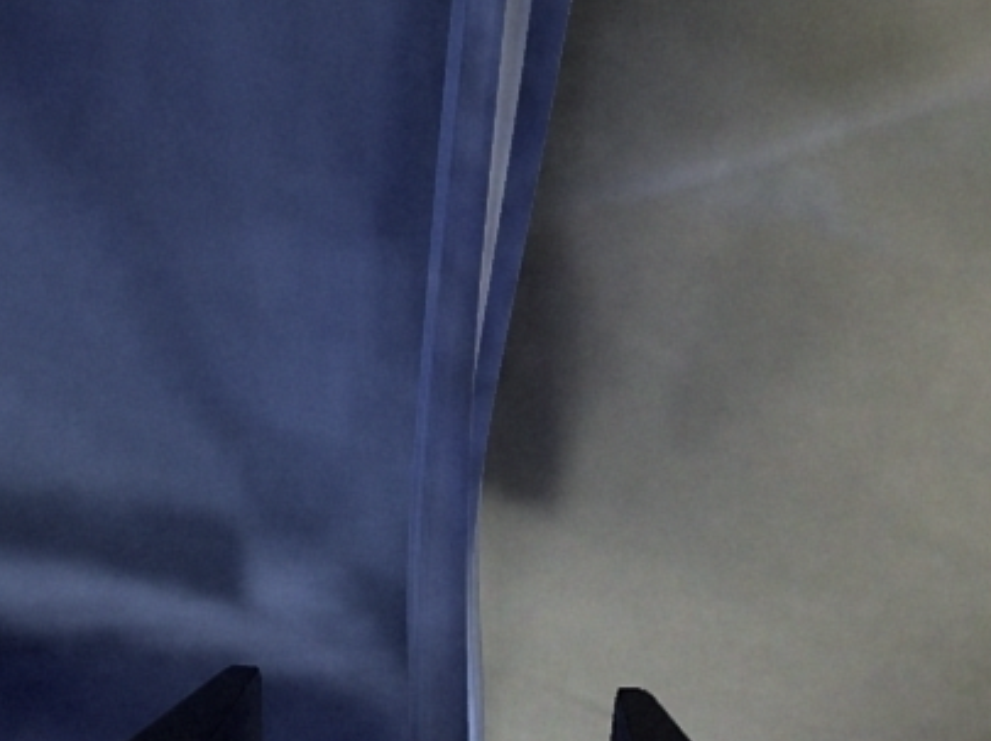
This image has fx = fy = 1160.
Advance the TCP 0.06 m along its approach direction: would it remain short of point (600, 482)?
No.
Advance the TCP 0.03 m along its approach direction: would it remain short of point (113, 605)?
No.
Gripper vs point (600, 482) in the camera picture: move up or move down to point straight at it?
up
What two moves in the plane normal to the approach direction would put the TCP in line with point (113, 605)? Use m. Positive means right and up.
[-0.036, 0.001]
